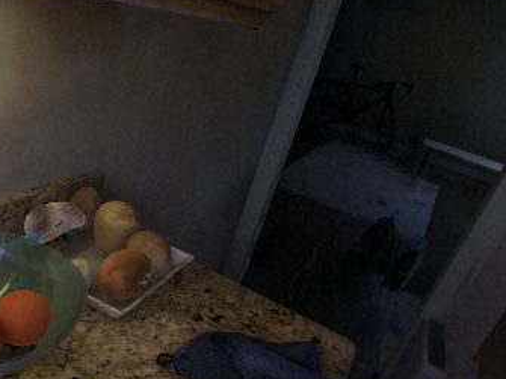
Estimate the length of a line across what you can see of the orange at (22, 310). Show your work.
Real span ≈ 7.3 cm
Endpoints: (22, 290), (22, 345)
Apparent span = 345 - 290 = 55 px
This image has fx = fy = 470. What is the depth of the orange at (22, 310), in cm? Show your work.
Distance = focal length × real span / apparent span = 470 × 7.3 / 55 = 62.4 cm
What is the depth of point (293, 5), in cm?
173.9
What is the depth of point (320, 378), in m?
0.748
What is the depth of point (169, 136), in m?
1.321
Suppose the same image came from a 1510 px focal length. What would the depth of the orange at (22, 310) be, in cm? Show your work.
Distance = focal length × real span / apparent span = 1510 × 7.3 / 55 = 200.4 cm
